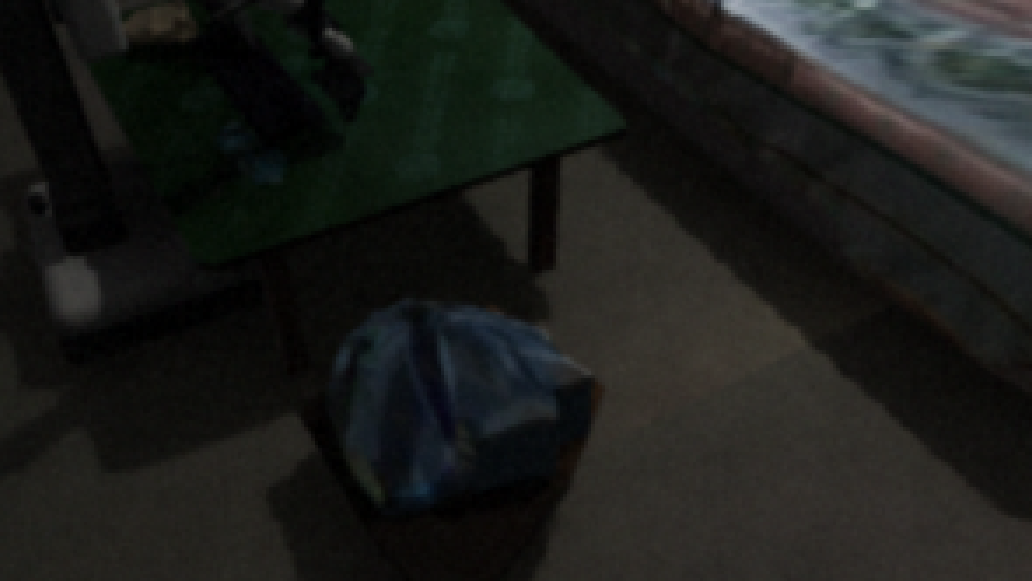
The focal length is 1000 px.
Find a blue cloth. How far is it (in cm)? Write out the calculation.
Pixel: (453, 421)
Edge pixels: (336, 428), (573, 361)
Apparent size = sqrt((573 - 336)^2 + (428 - 361)^2) = 246 px
Real size: about 40.7 cm
Depth = focal length * real size / apparent size = 1000 * 40.7 / 246 = 165.4 cm
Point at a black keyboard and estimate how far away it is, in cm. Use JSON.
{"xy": [250, 92], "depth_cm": 201.1}
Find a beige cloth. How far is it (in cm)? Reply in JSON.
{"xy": [145, 29], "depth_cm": 220.6}
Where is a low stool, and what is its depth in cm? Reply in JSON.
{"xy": [446, 537], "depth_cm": 159.4}
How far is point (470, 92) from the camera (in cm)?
200.3
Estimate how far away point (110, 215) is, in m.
2.053
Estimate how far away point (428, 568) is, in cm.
155.8
